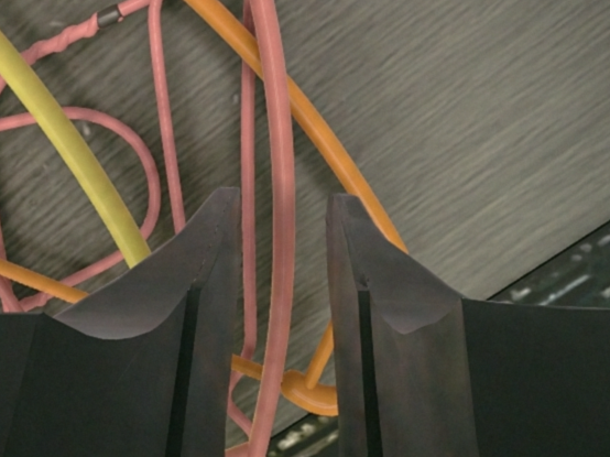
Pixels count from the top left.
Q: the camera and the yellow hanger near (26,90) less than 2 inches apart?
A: No.
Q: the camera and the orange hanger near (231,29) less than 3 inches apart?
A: No.
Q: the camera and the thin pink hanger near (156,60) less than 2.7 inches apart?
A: No.
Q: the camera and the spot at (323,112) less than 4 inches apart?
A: No.
